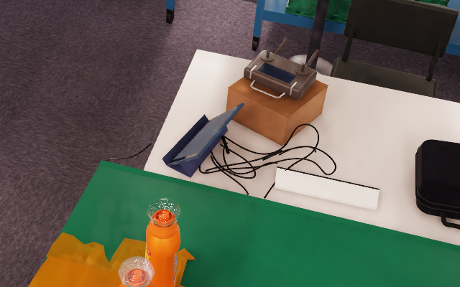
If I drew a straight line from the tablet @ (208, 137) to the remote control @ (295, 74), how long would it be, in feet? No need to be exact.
approx. 1 ft
